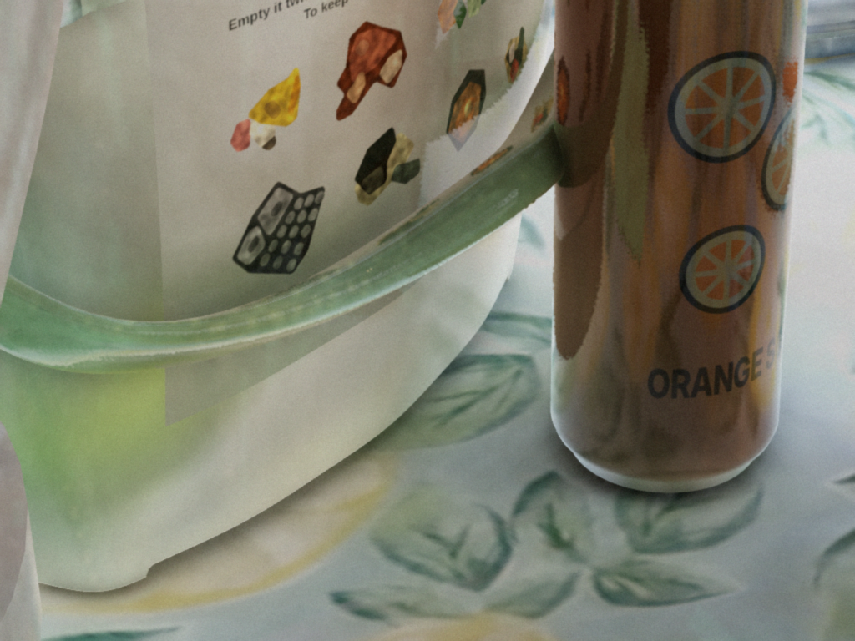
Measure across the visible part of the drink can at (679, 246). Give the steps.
True size ≈ 5.6 cm
Opposite edges: (553, 245), (790, 247)
Apparent size = sqrt((790 - 553)^2 + (247 - 245)^2) = 237 px
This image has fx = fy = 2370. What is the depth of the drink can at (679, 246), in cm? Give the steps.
Distance = focal length * true size / apparent size = 2370 * 5.6 / 237 = 56.0 cm
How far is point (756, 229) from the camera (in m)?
0.545
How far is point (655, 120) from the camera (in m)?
0.524
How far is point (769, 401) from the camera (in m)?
0.579
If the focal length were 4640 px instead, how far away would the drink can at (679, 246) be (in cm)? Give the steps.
Distance = focal length * true size / apparent size = 4640 * 5.6 / 237 = 109.6 cm
